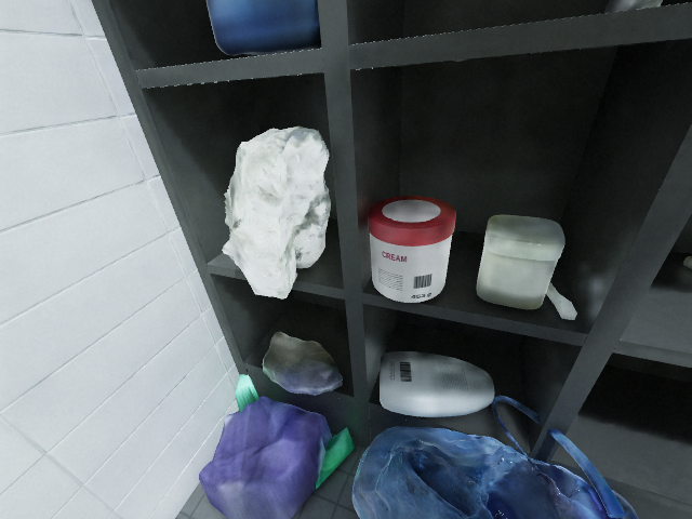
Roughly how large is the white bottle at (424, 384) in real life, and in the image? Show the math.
Actual size ≈ 17.0 cm
Edges: (379, 384), (492, 384)
Size in the image = 492 − 379 = 113 px
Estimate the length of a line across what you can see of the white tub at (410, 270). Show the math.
Actual size ≈ 8.3 cm
Edges: (372, 267), (446, 269)
Size in the image = √((446 − 372)² + (269 − 267)²) = 74 px
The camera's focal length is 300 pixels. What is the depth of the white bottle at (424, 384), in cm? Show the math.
Depth = focal length × actual size ÷ size in the image = 300 × 17.0 ÷ 113 = 45.1 cm
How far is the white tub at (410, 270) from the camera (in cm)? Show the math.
Depth = focal length × actual size ÷ size in the image = 300 × 8.3 ÷ 74 = 33.6 cm
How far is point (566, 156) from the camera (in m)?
0.387
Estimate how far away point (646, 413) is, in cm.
44.3
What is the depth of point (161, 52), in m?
0.353
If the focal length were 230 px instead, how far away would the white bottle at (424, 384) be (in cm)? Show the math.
Depth = focal length × actual size ÷ size in the image = 230 × 17.0 ÷ 113 = 34.6 cm
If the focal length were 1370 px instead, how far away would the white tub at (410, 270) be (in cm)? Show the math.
Depth = focal length × actual size ÷ size in the image = 1370 × 8.3 ÷ 74 = 153.7 cm
